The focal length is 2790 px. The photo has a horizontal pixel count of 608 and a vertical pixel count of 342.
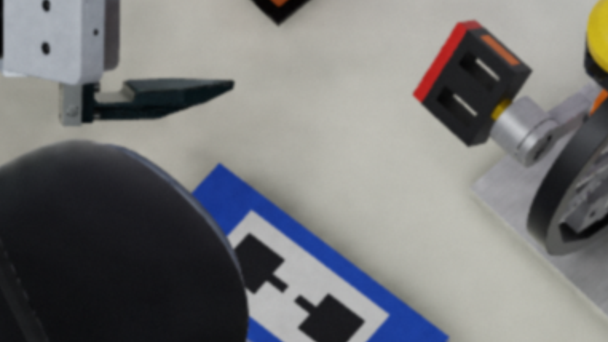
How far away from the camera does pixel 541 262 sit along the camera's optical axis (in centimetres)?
141.1

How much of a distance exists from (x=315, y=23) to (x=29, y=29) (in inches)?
9.39

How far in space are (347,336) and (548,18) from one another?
21.9 centimetres

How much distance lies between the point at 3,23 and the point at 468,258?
0.916 feet

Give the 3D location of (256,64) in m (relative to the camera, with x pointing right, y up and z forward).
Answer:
(-0.025, 0.056, 1.473)

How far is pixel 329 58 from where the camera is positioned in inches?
57.94

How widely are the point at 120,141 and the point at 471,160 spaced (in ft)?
0.60

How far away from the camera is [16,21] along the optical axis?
1.29 metres

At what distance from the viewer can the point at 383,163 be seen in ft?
4.74

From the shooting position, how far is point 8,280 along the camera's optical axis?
70.7 centimetres

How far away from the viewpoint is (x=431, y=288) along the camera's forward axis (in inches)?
55.66

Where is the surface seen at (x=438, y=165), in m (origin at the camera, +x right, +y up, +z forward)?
(0.069, 0.003, 1.442)

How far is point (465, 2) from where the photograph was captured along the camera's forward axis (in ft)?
4.86

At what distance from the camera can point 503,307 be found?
140.7cm
